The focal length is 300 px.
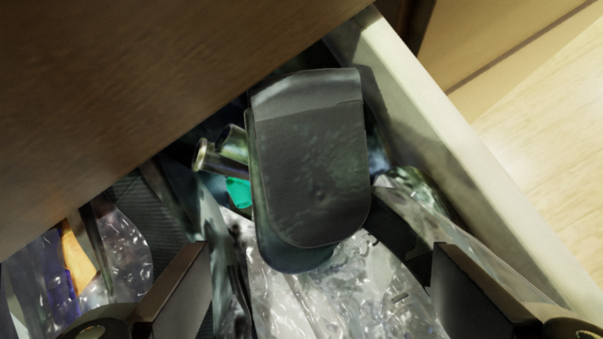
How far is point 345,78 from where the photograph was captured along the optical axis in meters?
0.133

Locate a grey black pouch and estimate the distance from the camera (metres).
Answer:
(319,117), 0.132 metres

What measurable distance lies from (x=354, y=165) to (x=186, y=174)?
0.110m

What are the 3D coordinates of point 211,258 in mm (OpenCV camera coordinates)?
(-48, 47, 161)

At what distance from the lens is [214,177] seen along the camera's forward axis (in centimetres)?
21.0

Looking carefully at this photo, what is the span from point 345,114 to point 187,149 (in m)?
0.119

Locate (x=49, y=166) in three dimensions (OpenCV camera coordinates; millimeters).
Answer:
(-76, -1, 90)

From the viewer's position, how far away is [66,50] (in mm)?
64

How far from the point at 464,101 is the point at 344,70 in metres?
0.368

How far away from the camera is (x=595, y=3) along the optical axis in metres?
0.315

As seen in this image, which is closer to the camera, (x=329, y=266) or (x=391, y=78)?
(x=391, y=78)

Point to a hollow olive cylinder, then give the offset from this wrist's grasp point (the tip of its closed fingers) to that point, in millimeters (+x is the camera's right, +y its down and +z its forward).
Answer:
(233, 144), offset (-36, -42, 27)

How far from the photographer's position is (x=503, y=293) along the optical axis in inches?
2.65

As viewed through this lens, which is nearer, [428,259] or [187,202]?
[428,259]

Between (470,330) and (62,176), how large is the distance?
0.126m

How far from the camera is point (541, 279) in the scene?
0.111 meters

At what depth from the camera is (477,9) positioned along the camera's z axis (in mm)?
170

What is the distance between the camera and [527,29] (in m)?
0.273

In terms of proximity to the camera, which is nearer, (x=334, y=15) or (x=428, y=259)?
(x=334, y=15)
